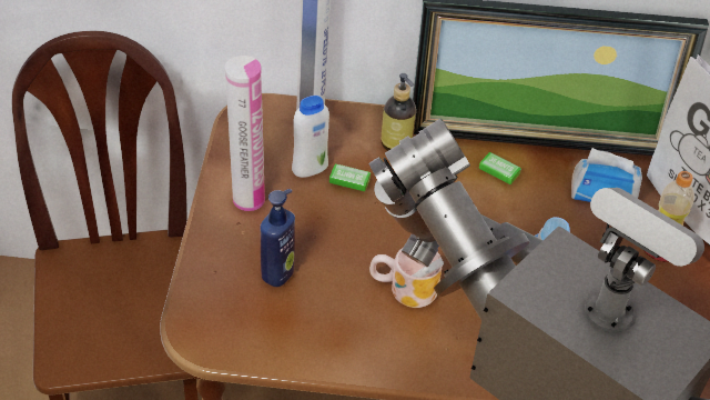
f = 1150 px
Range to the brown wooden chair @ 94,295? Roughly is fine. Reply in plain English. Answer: Looking through the camera, the brown wooden chair @ 94,295 is about 279 centimetres away.
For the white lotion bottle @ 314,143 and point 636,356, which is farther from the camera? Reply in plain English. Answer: In this photo, of the white lotion bottle @ 314,143 and point 636,356, the more distant one is the white lotion bottle @ 314,143.
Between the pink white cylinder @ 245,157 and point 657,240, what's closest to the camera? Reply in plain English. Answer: Between the pink white cylinder @ 245,157 and point 657,240, the lens is nearest to point 657,240.
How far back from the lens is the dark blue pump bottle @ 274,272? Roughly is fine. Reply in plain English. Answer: The camera is separated from the dark blue pump bottle @ 274,272 by 236 centimetres.
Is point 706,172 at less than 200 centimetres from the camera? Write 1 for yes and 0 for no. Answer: 0
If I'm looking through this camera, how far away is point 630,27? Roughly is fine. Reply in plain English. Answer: Along the camera's viewing axis, point 630,27 is 251 centimetres out.
